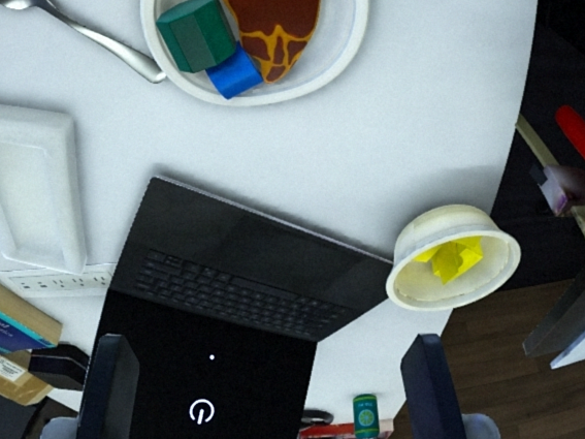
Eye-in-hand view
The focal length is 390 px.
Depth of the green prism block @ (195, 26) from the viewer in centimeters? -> 20.8 centimeters
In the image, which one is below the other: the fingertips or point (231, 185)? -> the fingertips
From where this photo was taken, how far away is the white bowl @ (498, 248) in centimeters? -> 38.2 centimeters
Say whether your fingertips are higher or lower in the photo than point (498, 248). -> lower
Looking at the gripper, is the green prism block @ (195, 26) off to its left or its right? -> left
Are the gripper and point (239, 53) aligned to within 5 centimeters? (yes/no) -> yes
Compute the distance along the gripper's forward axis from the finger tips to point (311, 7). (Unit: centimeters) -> 18.7 centimeters
